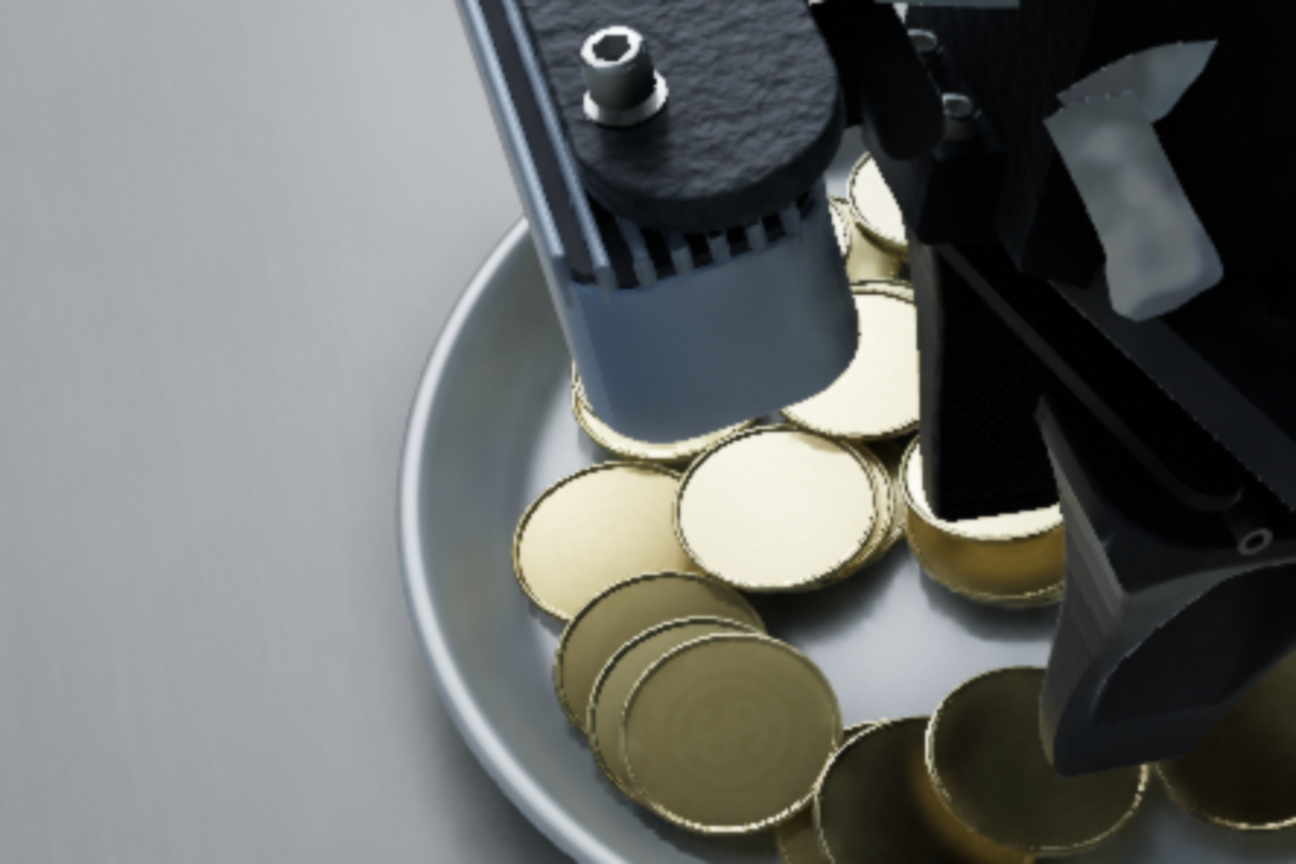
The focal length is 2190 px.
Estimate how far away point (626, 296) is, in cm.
16.8
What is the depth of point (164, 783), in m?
0.336
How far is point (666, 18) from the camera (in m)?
0.176
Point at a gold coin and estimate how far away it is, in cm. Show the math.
Location: (757, 716)
Edges: (618, 735), (843, 735)
Size in pixels = 843 − 618 = 225 px
Physical size ≈ 3.4 cm
Distance = focal length × physical size ÷ size in pixels = 2190 × 3.4 ÷ 225 = 33.1 cm
